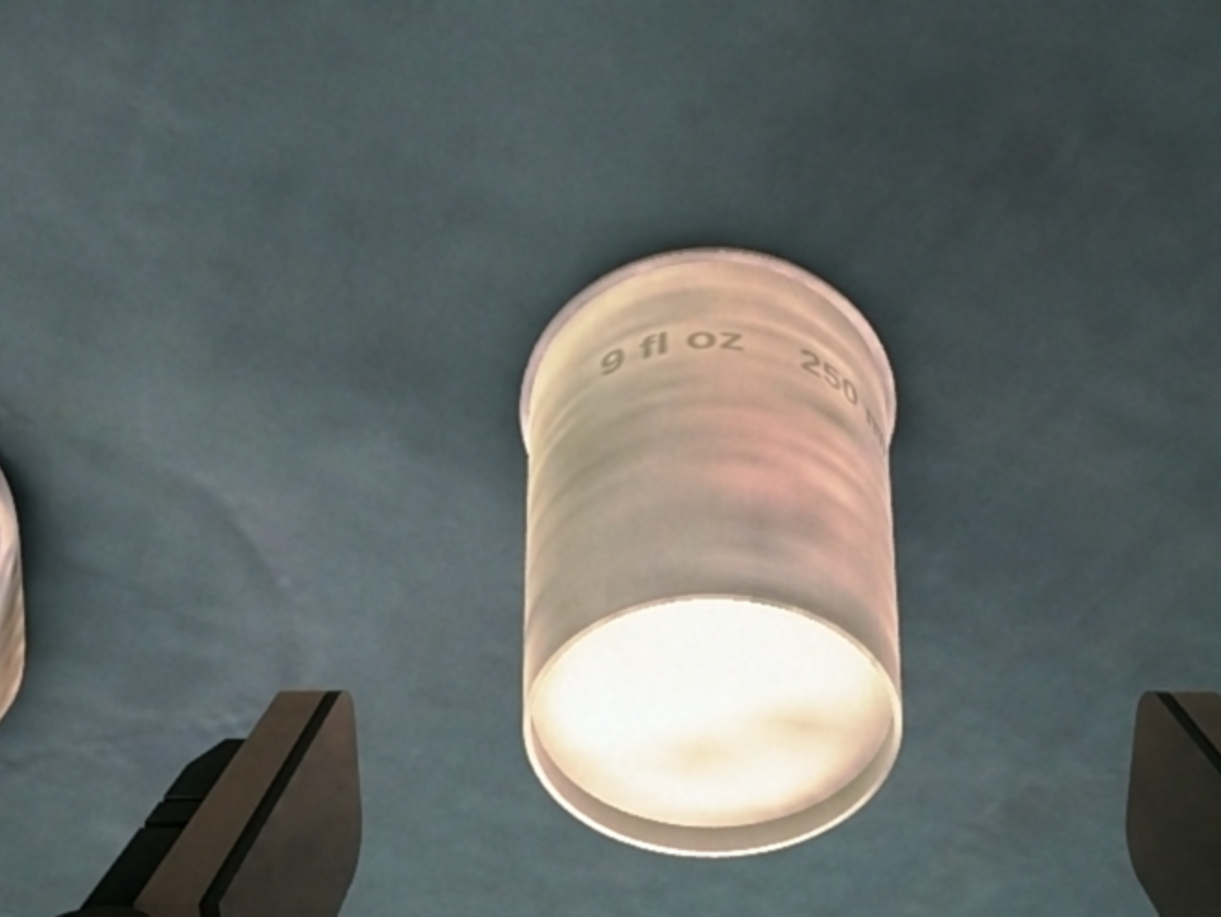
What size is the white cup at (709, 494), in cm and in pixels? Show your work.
True size ~ 10.2 cm
Edges: (707, 247), (714, 855)
Size in the image = sqrt((714 - 707)**2 + (855 - 247)**2) = 608 px
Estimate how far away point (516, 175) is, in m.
0.207
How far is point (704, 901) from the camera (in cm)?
31.6
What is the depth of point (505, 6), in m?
0.192
